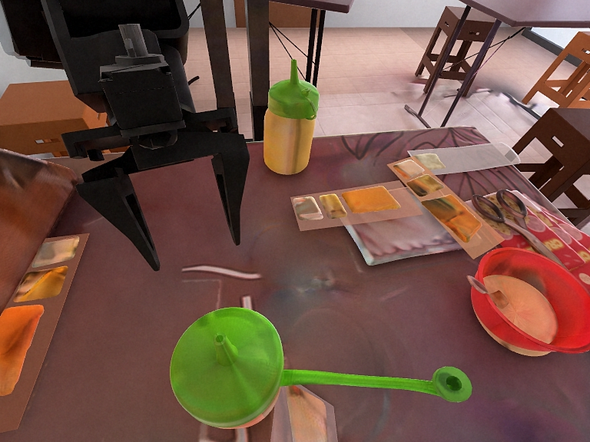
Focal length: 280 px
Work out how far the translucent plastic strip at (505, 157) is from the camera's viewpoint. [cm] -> 44.4
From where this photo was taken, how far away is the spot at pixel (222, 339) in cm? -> 13.7
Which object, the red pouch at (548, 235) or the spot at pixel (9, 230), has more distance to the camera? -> red pouch at (548, 235)
